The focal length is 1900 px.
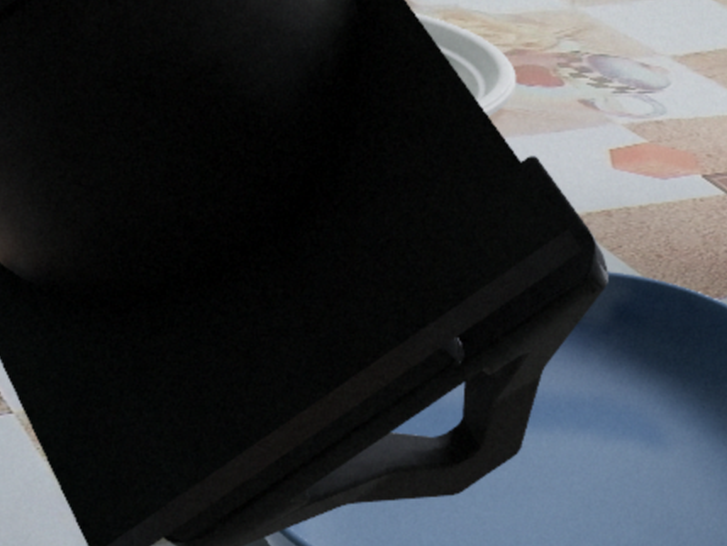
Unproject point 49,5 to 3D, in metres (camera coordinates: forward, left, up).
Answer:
(0.182, 0.030, 0.025)

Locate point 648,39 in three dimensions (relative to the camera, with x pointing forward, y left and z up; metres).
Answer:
(0.779, -0.116, 0.095)

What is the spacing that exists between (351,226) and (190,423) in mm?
29

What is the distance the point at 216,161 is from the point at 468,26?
22.84 inches

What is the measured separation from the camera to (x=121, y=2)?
0.187 metres

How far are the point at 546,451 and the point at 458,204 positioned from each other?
0.239m

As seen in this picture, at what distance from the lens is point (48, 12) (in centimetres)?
18.2

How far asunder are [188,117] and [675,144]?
0.477 metres

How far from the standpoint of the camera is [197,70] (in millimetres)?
200

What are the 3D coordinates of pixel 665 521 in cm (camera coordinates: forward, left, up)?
(42.3, -6.7, -5.5)

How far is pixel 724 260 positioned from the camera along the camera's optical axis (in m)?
0.573

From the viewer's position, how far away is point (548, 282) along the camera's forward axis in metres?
0.241

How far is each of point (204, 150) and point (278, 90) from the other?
11 millimetres

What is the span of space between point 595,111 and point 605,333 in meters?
0.217

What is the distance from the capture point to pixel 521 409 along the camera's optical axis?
293 mm

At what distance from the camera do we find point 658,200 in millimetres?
614

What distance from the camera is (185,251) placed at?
22.0 cm

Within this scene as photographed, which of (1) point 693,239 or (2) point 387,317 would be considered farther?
(1) point 693,239

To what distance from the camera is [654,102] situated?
70.5 cm

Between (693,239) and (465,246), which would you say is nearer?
(465,246)
